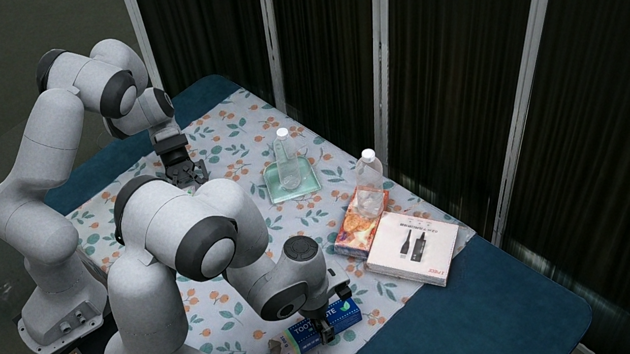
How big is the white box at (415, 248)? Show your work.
Real size ≈ 19.9 cm
Endpoints: (373, 239), (452, 256)
Size in the image = √((452 − 373)² + (256 − 239)²) = 81 px
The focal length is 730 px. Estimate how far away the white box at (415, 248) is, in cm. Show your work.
Distance = focal length × real size ÷ size in the image = 730 × 19.9 ÷ 81 = 179.3 cm
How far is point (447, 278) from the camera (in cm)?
175.5
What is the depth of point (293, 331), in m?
1.681
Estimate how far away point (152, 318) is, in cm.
111.5
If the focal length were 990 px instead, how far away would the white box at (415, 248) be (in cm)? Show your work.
Distance = focal length × real size ÷ size in the image = 990 × 19.9 ÷ 81 = 243.2 cm
